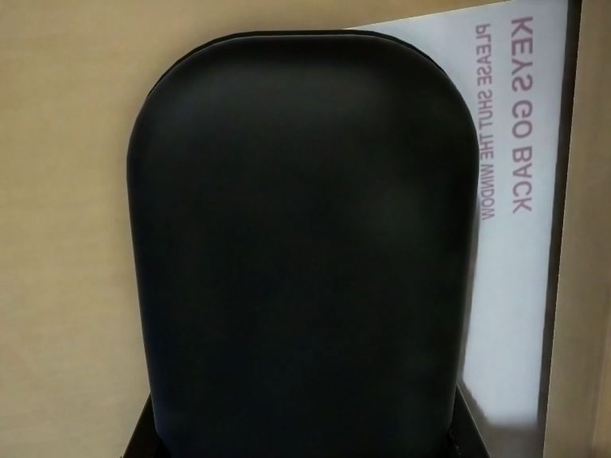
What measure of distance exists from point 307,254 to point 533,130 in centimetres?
6.9

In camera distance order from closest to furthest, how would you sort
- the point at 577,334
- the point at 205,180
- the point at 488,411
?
1. the point at 205,180
2. the point at 577,334
3. the point at 488,411

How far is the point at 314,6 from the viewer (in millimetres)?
104

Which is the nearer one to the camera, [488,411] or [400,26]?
[400,26]

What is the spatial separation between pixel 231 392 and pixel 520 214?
3.27 inches

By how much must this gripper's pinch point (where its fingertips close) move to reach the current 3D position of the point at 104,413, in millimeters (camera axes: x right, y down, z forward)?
(-57, 9, 6)

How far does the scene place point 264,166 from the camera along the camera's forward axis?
0.255 feet

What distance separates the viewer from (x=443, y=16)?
0.105 metres

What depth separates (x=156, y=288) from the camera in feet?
0.282

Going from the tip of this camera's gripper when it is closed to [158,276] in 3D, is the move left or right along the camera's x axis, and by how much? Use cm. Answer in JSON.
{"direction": "left", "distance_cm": 2.6}

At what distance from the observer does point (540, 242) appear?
126 millimetres

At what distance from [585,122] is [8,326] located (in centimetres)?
14.3

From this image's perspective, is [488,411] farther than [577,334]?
Yes

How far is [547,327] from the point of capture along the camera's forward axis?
135 mm

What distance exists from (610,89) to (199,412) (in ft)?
0.313

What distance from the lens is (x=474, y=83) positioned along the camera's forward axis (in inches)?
4.35

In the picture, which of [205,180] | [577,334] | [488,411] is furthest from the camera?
[488,411]

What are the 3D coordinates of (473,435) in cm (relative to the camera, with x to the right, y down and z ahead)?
(3.5, 4.3, 10.1)

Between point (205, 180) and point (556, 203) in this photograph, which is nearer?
point (205, 180)

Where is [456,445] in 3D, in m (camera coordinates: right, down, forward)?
(0.031, 0.044, 0.098)

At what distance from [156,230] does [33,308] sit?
65 mm

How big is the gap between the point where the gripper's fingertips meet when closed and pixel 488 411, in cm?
5.7

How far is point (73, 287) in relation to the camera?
0.123 m

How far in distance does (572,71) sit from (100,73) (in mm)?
107

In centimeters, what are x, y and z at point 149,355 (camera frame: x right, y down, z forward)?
(-3.0, 2.5, 9.3)

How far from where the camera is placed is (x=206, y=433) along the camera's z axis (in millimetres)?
95
